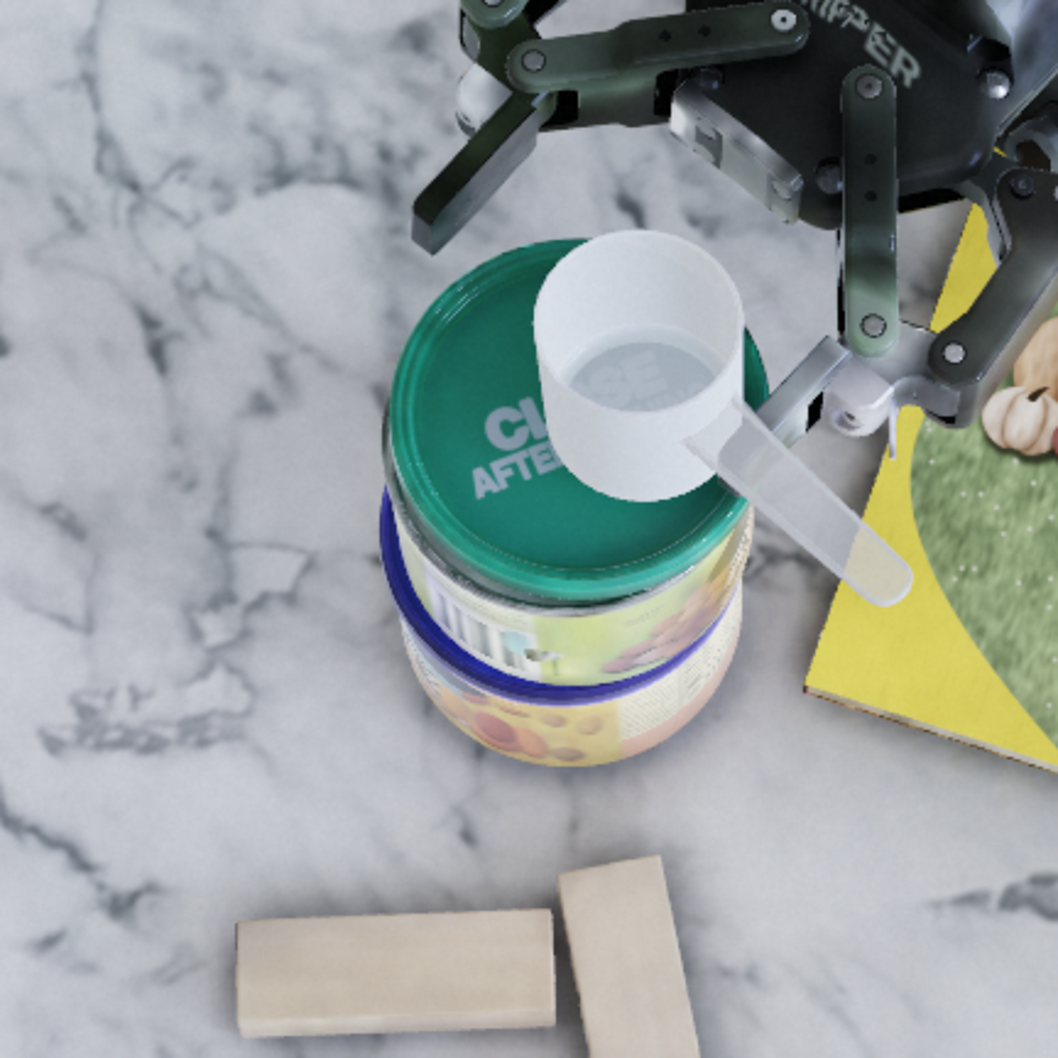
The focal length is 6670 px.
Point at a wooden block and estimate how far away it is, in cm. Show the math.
Position in the image: (618, 946)
Opposite edges: (573, 976), (680, 954)
Apparent size = √((680 - 573)² + (976 - 954)²) = 109 px
True size ≈ 2.6 cm
Depth = focal length · true size / apparent size = 6670 · 2.6 / 109 = 159.1 cm
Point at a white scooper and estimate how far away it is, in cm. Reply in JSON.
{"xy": [623, 366], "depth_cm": 151.6}
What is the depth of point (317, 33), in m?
1.69
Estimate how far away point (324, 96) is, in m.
1.68
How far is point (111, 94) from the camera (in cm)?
168.3
